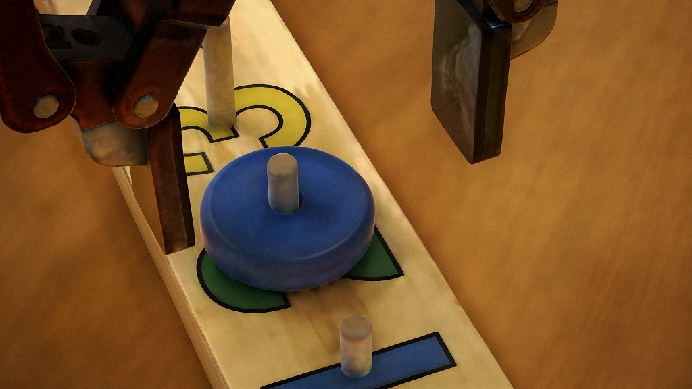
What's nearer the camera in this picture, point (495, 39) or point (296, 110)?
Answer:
point (495, 39)
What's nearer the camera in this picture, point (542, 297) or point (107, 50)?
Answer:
point (107, 50)
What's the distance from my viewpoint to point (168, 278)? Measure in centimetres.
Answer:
around 36.2 cm
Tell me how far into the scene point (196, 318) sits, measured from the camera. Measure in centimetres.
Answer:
around 34.6 cm
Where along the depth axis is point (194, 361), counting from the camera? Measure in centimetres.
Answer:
around 35.3 cm
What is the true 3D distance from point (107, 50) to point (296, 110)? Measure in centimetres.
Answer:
around 9.7 cm
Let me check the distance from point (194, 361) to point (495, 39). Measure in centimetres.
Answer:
around 9.5 cm
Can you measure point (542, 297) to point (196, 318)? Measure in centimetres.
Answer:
around 7.9 cm
